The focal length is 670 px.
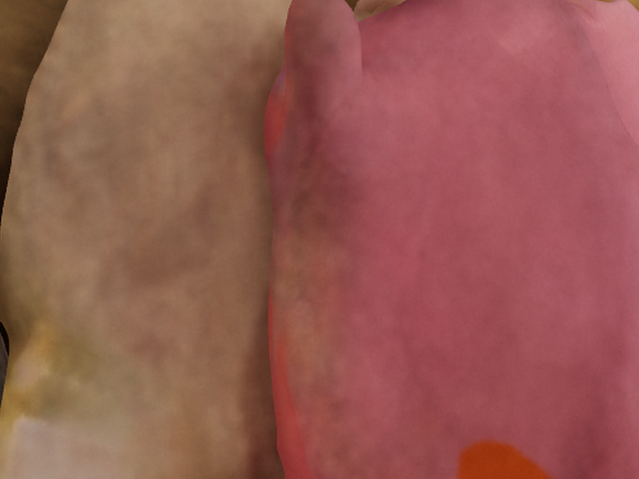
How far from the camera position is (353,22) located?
0.09 m

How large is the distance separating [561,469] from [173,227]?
0.229 ft

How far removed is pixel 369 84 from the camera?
10.0cm

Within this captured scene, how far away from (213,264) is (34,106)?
0.04 m

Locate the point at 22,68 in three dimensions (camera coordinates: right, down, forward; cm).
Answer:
(-6.4, -3.5, 13.0)

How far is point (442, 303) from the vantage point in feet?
0.32

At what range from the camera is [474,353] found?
0.09m

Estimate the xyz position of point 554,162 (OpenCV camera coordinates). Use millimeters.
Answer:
(39, -13, 107)

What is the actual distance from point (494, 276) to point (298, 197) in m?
0.03

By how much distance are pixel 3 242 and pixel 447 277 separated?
0.08 m

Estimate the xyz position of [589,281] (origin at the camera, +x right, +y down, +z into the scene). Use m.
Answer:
(0.041, 0.007, 0.098)

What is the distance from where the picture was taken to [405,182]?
0.10m

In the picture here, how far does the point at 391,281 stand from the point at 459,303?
0.034ft

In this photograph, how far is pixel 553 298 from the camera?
95mm

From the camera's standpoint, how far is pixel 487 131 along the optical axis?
10.8 cm

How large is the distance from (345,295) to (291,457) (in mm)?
30

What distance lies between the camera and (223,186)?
0.359 feet

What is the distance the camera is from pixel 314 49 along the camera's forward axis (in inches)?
3.39
